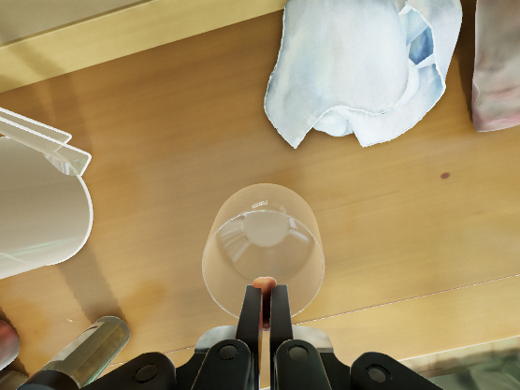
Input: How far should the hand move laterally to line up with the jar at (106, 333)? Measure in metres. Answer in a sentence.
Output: The lateral shift required before the jaws line up with the jar at (106, 333) is 0.17 m to the left.
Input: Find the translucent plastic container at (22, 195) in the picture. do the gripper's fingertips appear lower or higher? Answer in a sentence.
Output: The gripper's fingertips are lower in the picture.
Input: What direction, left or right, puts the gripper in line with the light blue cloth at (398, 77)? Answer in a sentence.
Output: Horizontally, the light blue cloth at (398, 77) is offset from the gripper to the right.
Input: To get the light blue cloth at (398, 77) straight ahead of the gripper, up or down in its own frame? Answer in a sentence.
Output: To aim directly at the light blue cloth at (398, 77), the end effector must shift, in its own frame, up.
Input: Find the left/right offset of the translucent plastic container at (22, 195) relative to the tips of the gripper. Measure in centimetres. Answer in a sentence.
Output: The lateral offset of the translucent plastic container at (22, 195) from the gripper fingertips is 19 cm to the left.
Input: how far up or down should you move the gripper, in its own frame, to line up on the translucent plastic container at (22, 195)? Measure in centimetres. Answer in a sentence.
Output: The gripper's vertical error to the translucent plastic container at (22, 195), expressed in its own frame, is 4 cm up.
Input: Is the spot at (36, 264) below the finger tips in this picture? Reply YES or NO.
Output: NO.
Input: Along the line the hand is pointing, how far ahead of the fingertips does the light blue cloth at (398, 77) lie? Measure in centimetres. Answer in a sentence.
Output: The axial distance from the jaws to the light blue cloth at (398, 77) is 12 cm.
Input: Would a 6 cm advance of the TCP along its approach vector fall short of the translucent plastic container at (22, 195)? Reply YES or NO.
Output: YES
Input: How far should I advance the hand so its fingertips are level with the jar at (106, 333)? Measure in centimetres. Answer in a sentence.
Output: Along where the gripper points, the separation between its tips and the jar at (106, 333) is 11 cm.
